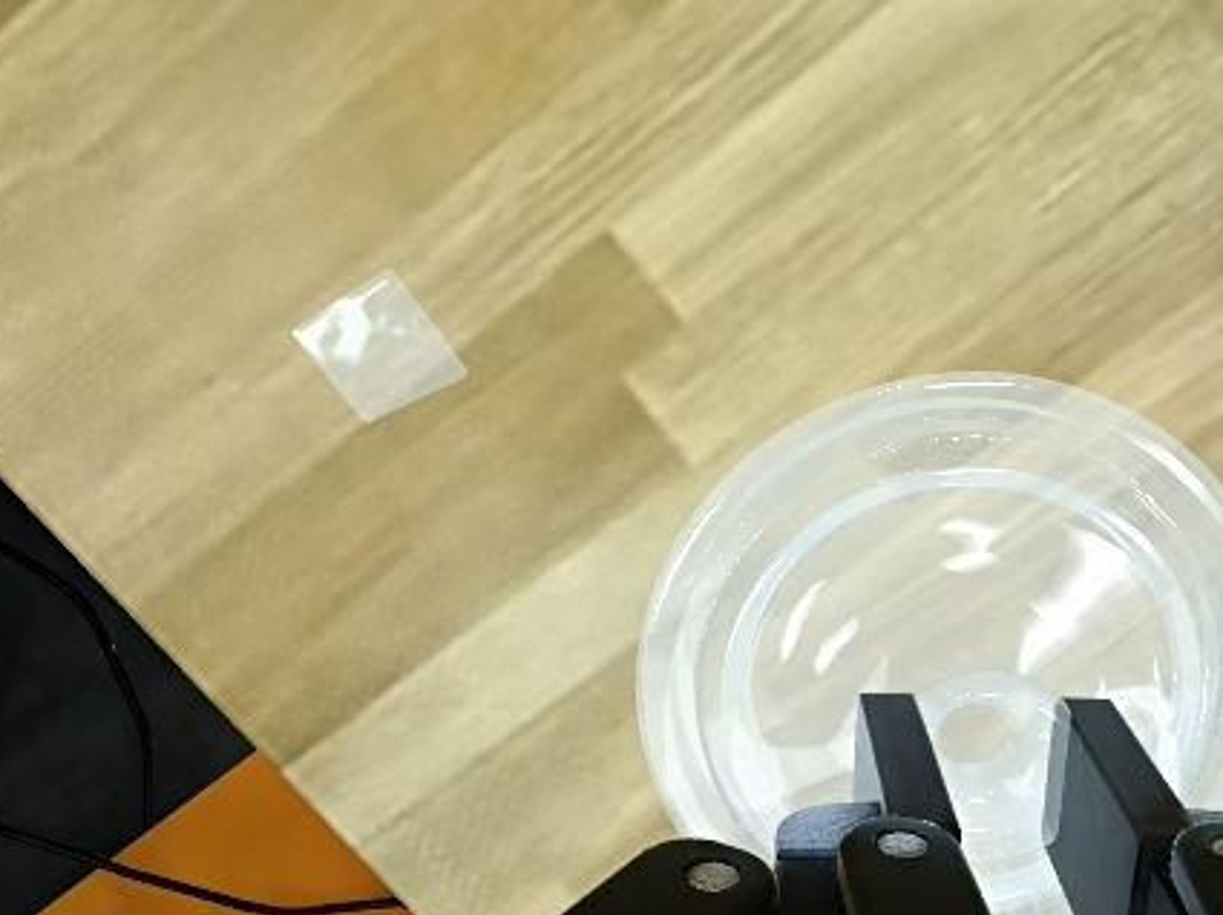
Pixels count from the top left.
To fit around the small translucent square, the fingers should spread 0.027m.
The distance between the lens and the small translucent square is 0.287m.
